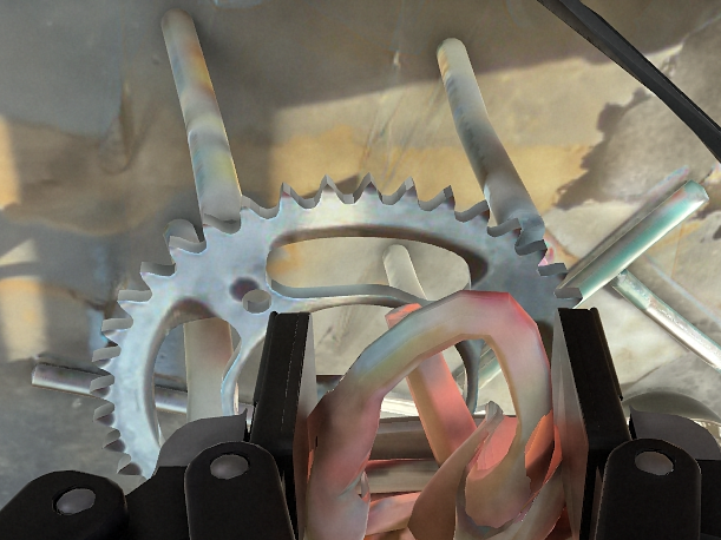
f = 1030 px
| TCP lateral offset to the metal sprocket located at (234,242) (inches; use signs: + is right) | -2.3 |
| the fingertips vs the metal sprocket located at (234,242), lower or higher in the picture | lower |
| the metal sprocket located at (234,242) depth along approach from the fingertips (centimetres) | 14.0 |
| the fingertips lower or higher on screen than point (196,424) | higher |
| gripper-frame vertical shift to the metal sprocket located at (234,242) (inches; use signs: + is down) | 2.0 |
